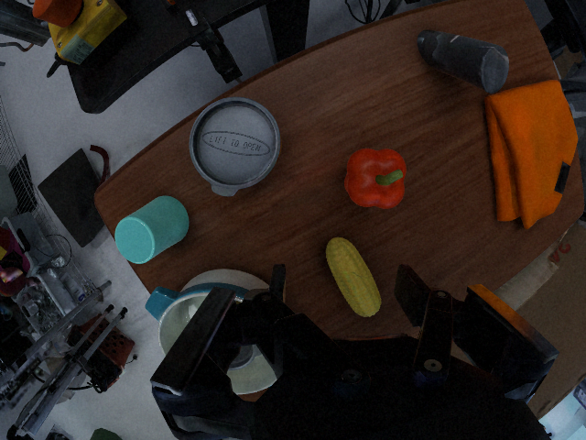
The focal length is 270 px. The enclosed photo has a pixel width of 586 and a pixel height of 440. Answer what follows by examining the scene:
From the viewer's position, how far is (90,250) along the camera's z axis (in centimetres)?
105.9

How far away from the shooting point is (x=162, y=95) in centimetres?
89.6

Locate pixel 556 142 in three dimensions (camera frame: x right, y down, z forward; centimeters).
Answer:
(31.9, -9.4, 21.3)

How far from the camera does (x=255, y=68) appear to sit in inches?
34.74

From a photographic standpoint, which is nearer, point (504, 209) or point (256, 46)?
point (504, 209)

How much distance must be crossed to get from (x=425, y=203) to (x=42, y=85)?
161.9cm

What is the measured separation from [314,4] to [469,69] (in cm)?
95.2

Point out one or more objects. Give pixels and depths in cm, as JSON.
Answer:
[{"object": "folded orange cloth", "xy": [522, 140], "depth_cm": 21.4}, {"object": "teal cup", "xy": [156, 223], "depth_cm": 19.7}, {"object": "dark grey cylinder", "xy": [450, 60], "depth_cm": 18.0}, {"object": "clamp", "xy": [200, 36], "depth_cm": 18.1}, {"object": "red bell pepper", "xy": [385, 178], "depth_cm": 17.6}, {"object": "dark grey bag", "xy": [70, 189], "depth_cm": 80.7}]

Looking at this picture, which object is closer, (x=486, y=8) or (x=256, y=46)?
(x=486, y=8)

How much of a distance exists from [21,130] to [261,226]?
1607 mm

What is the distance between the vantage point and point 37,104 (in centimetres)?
85.6

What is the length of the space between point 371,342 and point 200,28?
0.235 m

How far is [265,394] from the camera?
0.220 ft

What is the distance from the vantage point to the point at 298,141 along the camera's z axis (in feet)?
0.774

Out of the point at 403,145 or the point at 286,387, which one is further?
the point at 403,145

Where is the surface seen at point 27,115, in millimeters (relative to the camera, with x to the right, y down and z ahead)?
(-1373, -536, 863)

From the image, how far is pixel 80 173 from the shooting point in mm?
857

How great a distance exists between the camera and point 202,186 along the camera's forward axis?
0.245m
